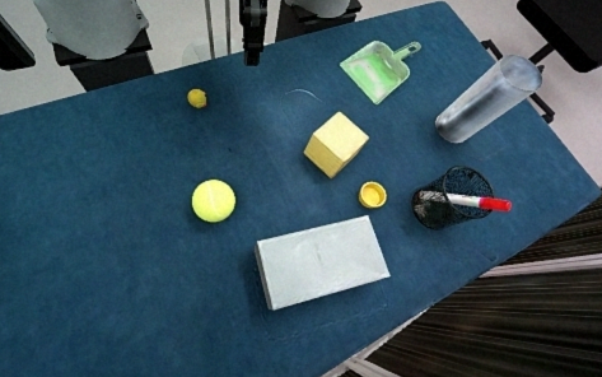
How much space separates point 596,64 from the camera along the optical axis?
128.0cm

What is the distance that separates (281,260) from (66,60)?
21.35 inches

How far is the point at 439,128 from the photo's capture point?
628mm

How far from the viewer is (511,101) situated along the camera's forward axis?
507 millimetres

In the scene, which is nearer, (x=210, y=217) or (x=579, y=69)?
(x=210, y=217)

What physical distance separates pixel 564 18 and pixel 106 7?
69.25 inches

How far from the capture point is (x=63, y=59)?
50.3 centimetres

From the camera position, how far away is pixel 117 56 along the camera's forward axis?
1.786 feet

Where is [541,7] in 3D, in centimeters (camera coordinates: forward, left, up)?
(135.1, -103.5, 77.9)

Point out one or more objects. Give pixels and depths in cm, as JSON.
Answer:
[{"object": "tall cylinder", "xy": [471, 112], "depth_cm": 55.6}, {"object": "light green dustpan", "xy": [369, 70], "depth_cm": 66.0}, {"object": "black pen cup", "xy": [419, 205], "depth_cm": 55.6}, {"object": "grey box", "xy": [321, 273], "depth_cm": 40.9}, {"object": "yellow cube", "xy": [325, 140], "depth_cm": 48.5}, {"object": "yellow-green tennis ball", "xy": [213, 201], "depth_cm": 41.3}]

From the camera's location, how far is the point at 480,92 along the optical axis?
20.80 inches

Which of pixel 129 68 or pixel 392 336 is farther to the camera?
pixel 392 336

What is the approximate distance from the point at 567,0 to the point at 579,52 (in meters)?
0.315

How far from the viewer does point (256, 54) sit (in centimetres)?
39.2

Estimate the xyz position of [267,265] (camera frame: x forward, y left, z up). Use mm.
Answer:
(397, 49, -111)

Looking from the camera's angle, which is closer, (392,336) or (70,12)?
(70,12)

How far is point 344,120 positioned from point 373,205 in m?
0.158

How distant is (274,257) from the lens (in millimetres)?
403
